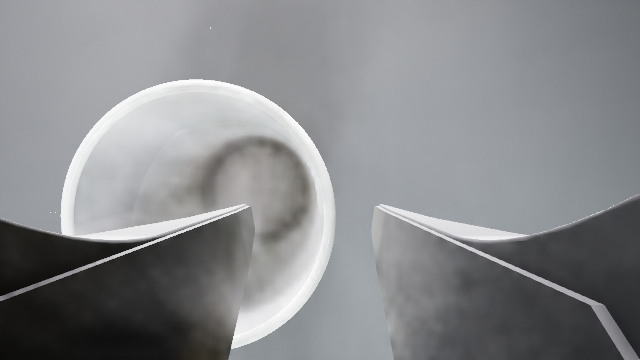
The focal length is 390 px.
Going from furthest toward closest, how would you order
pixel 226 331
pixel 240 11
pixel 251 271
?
1. pixel 240 11
2. pixel 251 271
3. pixel 226 331

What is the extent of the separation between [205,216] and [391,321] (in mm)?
51

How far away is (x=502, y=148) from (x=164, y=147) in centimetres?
19.7

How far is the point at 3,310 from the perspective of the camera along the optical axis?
0.029m

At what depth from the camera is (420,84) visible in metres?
0.241

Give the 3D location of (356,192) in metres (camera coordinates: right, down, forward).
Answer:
(0.023, 0.008, 0.244)

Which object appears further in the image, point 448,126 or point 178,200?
point 448,126

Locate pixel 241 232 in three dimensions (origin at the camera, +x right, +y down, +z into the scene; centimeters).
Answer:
(-2.1, 1.4, 10.1)

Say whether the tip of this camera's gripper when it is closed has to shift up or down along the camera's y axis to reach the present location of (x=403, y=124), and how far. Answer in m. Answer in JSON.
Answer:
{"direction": "up", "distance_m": 0.046}

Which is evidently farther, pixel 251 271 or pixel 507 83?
pixel 507 83

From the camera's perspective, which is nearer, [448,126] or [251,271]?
[251,271]

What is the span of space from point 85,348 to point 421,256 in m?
0.051

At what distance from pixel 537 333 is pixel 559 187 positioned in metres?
0.249

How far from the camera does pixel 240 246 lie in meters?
0.101

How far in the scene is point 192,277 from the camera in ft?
0.221

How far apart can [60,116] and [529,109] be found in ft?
0.958

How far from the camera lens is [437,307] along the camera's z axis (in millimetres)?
61

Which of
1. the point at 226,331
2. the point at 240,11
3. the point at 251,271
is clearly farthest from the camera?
the point at 240,11

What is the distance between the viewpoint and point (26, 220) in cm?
24.3

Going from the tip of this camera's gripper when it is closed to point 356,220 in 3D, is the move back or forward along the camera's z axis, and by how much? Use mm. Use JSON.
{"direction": "forward", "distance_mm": 126}

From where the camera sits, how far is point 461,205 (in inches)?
9.64

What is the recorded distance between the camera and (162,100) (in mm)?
121

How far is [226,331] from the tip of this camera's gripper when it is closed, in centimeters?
4.2

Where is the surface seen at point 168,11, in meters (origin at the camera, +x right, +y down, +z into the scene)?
(-0.093, -0.103, 0.237)

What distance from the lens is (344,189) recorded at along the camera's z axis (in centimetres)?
24.4

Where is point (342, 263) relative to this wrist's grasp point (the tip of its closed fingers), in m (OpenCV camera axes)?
(0.016, 0.042, 0.127)

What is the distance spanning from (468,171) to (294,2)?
15.1 centimetres
